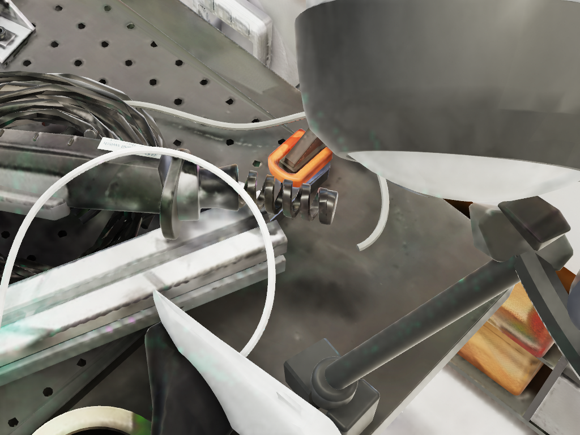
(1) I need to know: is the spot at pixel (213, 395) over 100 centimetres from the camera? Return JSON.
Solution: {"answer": false}
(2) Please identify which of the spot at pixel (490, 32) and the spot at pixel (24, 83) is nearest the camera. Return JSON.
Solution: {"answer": "spot at pixel (490, 32)"}
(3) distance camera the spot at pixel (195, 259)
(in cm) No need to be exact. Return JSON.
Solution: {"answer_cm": 58}
